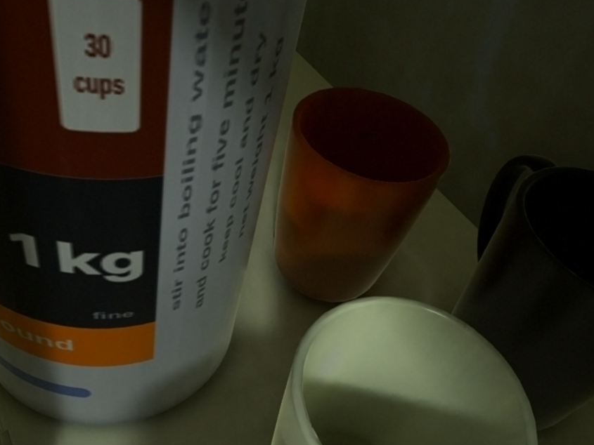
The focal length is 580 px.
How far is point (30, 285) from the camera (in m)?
0.191
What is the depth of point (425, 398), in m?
0.233
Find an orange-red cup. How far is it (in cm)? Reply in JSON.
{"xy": [331, 182], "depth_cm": 26.4}
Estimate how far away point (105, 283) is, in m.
0.189
